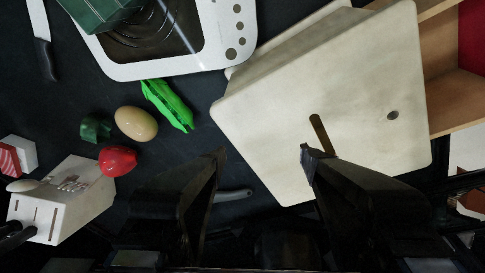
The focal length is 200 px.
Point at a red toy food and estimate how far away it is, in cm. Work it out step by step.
Pixel: (123, 158)
Opposite edges: (118, 149), (118, 176)
Size in the image = 176 - 149 = 27 px
Physical size ≈ 4.5 cm
Distance = focal length · physical size / size in the image = 200 · 4.5 / 27 = 33.3 cm
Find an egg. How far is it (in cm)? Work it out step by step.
Pixel: (130, 115)
Opposite edges: (126, 135), (145, 110)
Size in the image = √((145 - 126)² + (135 - 110)²) = 31 px
Physical size ≈ 4.2 cm
Distance = focal length · physical size / size in the image = 200 · 4.2 / 31 = 27.1 cm
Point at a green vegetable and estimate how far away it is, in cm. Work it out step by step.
Pixel: (158, 104)
Opposite edges: (140, 83), (182, 130)
Size in the image = √((182 - 140)² + (130 - 83)²) = 63 px
Physical size ≈ 7.9 cm
Distance = focal length · physical size / size in the image = 200 · 7.9 / 63 = 25.1 cm
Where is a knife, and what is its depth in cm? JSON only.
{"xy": [36, 7], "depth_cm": 21.9}
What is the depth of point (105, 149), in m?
0.31
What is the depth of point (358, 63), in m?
0.13
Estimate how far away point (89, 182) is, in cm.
32.9
